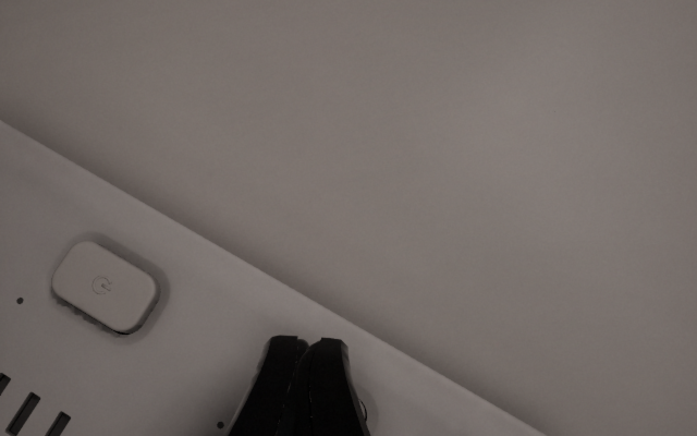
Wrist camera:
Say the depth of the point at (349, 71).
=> 6.1in
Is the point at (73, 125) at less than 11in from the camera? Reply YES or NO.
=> YES
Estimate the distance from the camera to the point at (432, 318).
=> 5.6in
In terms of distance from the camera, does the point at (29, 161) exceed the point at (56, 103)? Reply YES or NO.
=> NO
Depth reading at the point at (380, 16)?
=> 6.3in
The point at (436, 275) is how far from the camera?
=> 5.7in
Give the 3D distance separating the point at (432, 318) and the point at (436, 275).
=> 0.4in
